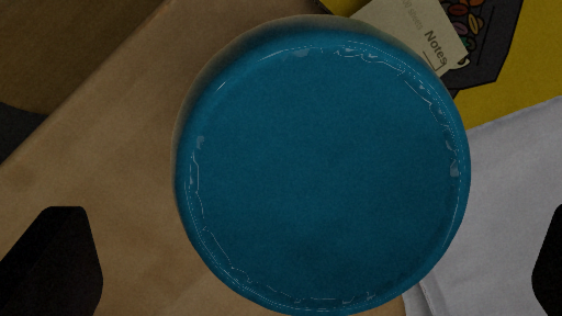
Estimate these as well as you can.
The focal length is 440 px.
How much left-right adjustment before the fingers are lined up with pixel (440, 313)? I need it in mm. Digits only. Count left as positive.

-83

wrist cam: pixel (480, 305) above or below the jaws' center line, how far
I need it in mm. Digits only. Positive means down.

+136

would 50 mm of forward travel leave the gripper short of pixel (480, 305)

Yes

Say how far the tool tip is from pixel (116, 75). I need it in mm. Digits only.

177

side-to-side offset of pixel (480, 305) from fingertips
I need it in mm. Digits only. Use signs: + is left.

-105

